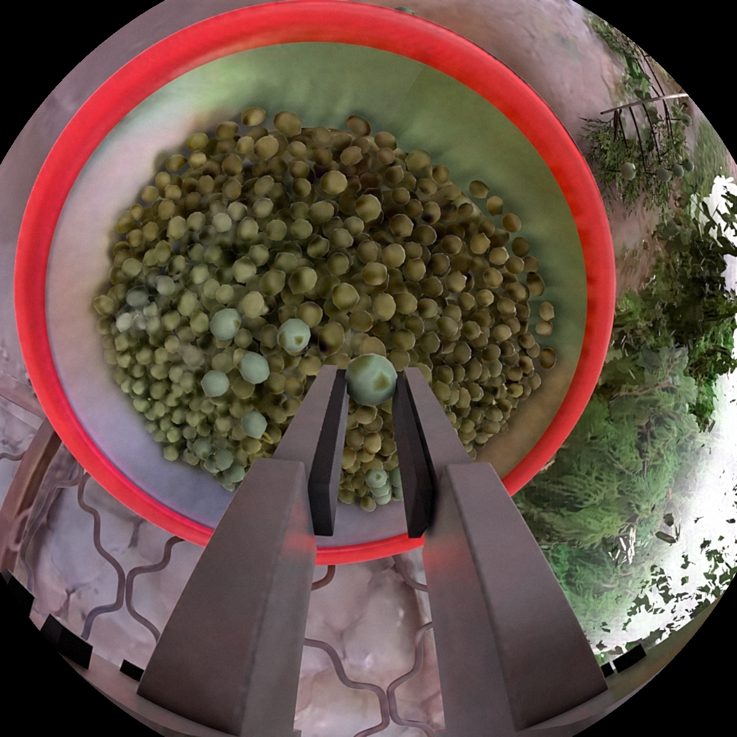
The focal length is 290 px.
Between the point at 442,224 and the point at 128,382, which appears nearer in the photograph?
the point at 442,224

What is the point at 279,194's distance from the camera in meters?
0.11

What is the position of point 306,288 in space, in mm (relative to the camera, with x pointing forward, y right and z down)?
(113, -25, -33)

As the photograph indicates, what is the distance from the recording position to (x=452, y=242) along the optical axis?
126mm

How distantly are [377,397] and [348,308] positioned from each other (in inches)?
2.34

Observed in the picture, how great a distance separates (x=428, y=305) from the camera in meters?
0.13

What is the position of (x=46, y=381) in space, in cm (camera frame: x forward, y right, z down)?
(9.6, -19.2, 0.8)

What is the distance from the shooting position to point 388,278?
128mm

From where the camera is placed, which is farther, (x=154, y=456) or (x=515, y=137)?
(x=154, y=456)

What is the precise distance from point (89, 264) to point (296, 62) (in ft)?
0.50

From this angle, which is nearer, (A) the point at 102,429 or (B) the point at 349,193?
(B) the point at 349,193

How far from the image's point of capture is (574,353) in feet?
0.49

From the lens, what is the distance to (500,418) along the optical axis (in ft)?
0.57

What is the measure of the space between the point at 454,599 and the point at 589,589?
0.58 metres

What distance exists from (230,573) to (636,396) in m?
0.43

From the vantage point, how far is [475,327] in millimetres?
137

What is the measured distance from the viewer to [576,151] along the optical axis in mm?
74
